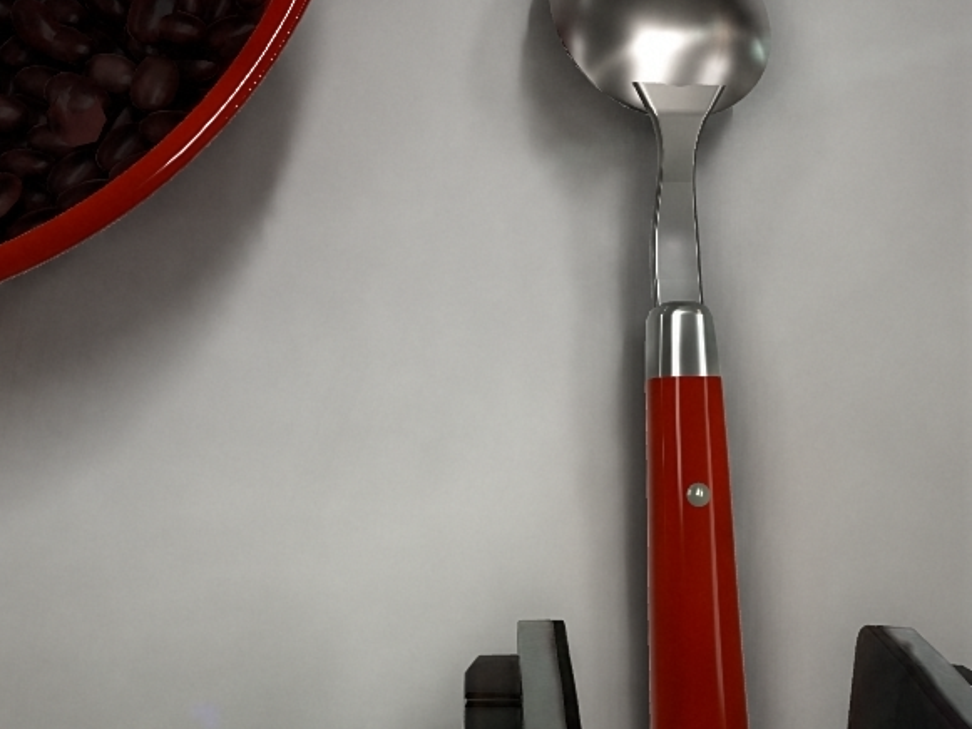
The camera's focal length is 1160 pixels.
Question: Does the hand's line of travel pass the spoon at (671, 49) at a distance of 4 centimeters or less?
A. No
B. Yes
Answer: A.

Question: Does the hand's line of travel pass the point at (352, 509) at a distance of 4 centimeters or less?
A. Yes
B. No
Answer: B.

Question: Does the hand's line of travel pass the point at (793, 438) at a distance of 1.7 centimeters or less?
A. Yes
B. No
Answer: B.

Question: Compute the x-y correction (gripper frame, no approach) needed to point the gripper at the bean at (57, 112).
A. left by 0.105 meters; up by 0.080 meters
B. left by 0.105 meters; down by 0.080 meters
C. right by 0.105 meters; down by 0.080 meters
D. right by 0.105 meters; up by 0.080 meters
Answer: A.

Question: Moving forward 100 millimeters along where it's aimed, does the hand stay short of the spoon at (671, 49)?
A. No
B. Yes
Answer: A.

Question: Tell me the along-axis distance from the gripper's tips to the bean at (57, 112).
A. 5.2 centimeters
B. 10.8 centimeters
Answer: A.

